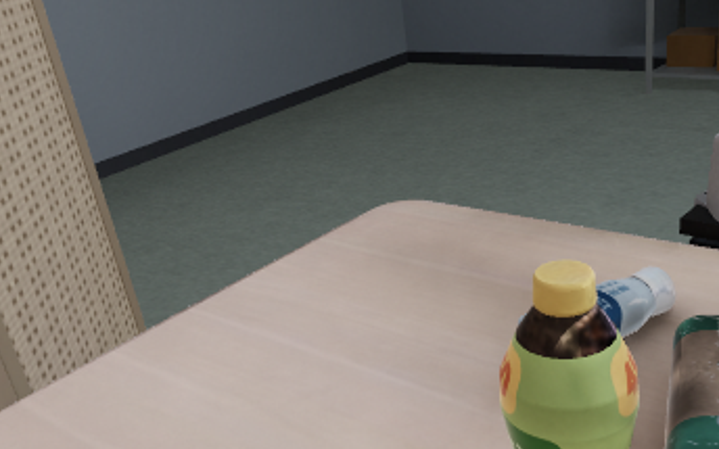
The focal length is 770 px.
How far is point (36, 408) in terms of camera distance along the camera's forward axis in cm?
67.2

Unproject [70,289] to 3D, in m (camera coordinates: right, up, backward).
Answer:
(-0.431, -0.100, -1.193)

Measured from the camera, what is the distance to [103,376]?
704 mm

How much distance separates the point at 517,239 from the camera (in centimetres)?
84.5

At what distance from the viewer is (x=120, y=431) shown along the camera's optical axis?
621 mm

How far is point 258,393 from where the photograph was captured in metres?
0.640

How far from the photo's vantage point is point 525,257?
0.799 metres

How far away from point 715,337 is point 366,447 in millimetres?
256

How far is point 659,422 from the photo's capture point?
1.721ft

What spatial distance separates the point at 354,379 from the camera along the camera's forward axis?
0.638 m

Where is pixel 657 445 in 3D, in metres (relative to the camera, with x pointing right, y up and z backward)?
(0.203, -0.151, -0.503)

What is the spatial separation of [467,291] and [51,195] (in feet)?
2.340

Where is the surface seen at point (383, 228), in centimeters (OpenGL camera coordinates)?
(3.0, -0.6, -92.8)

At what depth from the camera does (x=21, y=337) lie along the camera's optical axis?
40.56 inches
